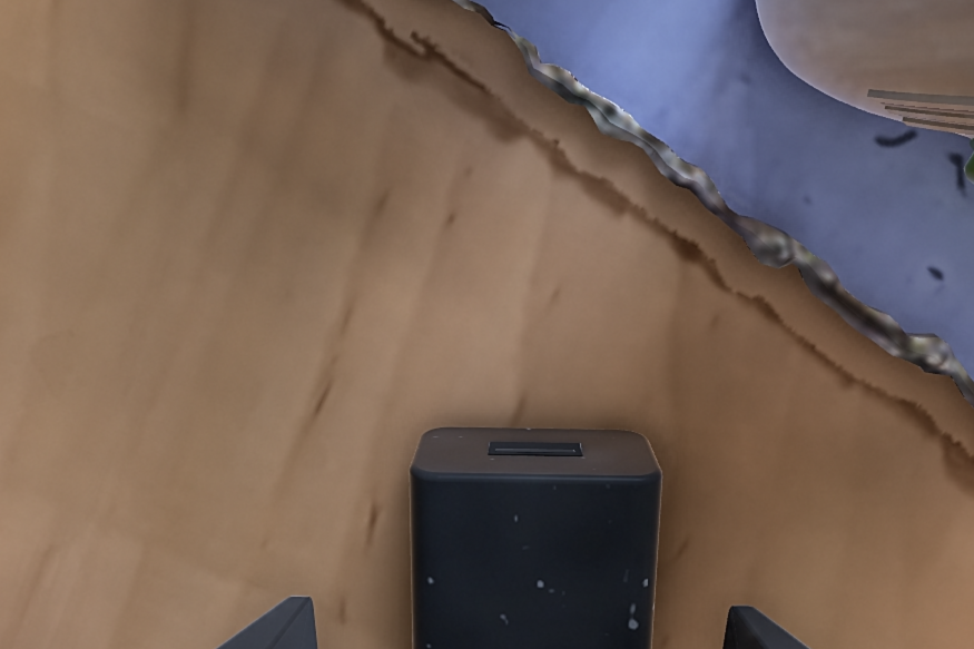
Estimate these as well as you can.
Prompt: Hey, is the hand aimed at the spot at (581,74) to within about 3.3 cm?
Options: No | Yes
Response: No

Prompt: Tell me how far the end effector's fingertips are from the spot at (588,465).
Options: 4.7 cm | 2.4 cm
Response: 2.4 cm

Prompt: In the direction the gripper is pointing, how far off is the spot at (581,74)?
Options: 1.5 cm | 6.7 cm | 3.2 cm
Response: 3.2 cm

